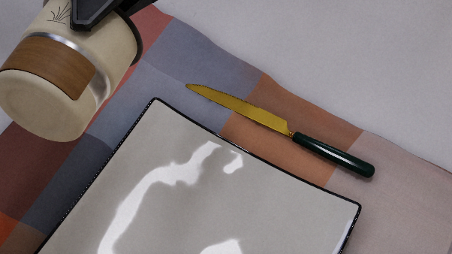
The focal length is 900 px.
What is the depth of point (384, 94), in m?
0.912
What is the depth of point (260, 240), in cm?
77.9
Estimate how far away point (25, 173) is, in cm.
79.0
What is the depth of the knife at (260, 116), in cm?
85.9
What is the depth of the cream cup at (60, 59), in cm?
60.0
